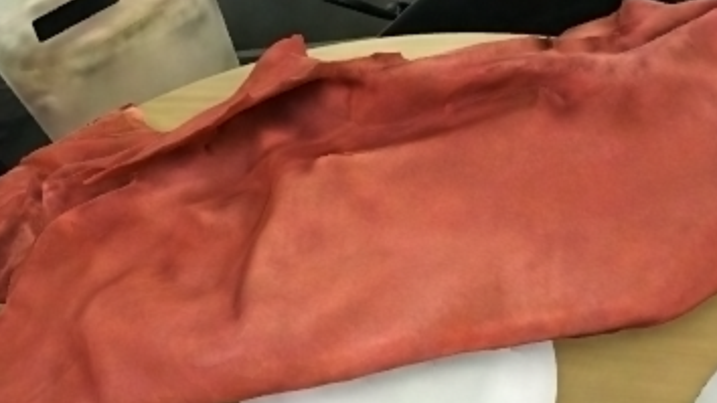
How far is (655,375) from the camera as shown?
13.94 inches

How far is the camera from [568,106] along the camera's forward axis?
40.7 centimetres

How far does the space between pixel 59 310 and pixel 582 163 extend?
0.334 m

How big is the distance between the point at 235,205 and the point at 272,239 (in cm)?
5.2

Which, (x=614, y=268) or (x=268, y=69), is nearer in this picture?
(x=614, y=268)

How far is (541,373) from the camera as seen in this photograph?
35.9 centimetres

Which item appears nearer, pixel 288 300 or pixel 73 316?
pixel 288 300

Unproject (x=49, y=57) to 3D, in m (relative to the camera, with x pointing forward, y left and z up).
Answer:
(0.955, 0.490, 0.227)

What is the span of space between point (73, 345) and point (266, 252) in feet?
0.410

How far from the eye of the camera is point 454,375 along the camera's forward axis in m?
0.356

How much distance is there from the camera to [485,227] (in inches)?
14.79

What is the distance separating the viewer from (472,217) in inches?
14.91

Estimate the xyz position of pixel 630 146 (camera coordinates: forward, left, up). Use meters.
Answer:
(0.390, -0.169, 0.034)

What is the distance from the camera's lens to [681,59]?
404 mm

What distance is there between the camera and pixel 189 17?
1049mm

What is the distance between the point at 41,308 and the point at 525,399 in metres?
0.295
